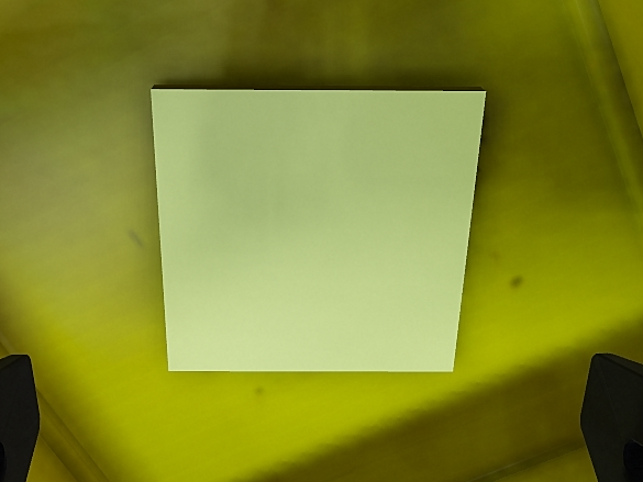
From the surface at column 497, row 97, how far is the surface at column 450, row 224?
=> ~33 millimeters
Need depth of the surface at column 312, row 238 from the camera.
=> ~184 millimeters
Could you check which is nearer to the camera, the surface at column 497, row 97 or the surface at column 225, row 480?
=> the surface at column 497, row 97
How much is the distance from the surface at column 78, row 317 to the surface at column 225, row 480?
=> ~68 millimeters
the depth at the surface at column 217, row 69?
=> ~170 millimeters
What is the depth value of the surface at column 78, row 317?
=> ~196 millimeters
Give the depth of the surface at column 450, row 224 relative to the camera.
=> ~184 millimeters
